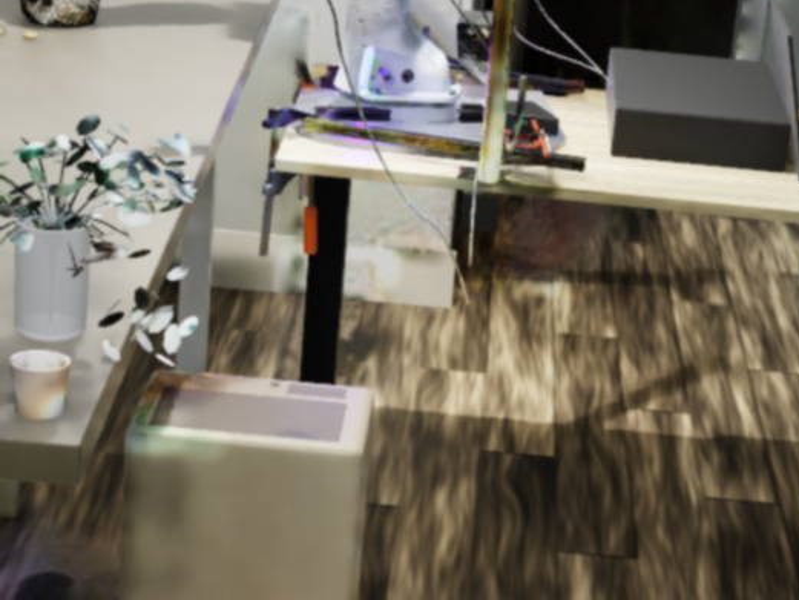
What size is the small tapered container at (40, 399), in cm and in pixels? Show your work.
True size ≈ 5.5 cm
Opposite edges: (12, 384), (67, 384)
Size in the image = 67 − 12 = 55 px
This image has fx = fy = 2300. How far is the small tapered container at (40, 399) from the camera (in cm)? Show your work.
Depth = focal length × true size ÷ size in the image = 2300 × 5.5 ÷ 55 = 230.0 cm
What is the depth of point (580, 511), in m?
4.507
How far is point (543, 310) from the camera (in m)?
5.621
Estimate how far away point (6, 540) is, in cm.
415.4
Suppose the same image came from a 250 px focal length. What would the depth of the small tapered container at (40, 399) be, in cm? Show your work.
Depth = focal length × true size ÷ size in the image = 250 × 5.5 ÷ 55 = 25.0 cm
